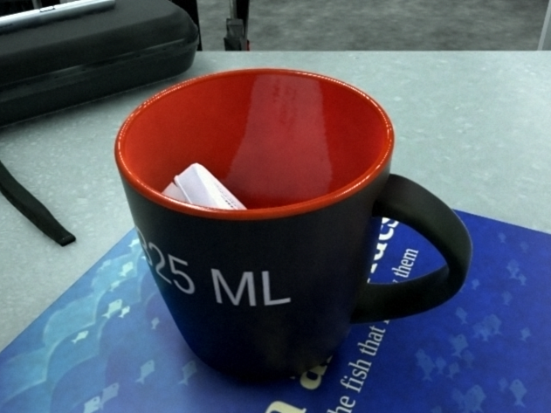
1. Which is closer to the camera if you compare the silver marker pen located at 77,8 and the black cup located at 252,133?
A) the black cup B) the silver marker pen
A
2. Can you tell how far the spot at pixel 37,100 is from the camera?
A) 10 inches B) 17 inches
B
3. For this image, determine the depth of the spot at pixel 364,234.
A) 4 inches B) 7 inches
B
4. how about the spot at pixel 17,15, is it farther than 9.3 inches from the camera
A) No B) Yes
B
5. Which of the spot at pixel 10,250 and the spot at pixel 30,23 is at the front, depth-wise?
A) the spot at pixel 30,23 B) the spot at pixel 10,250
B
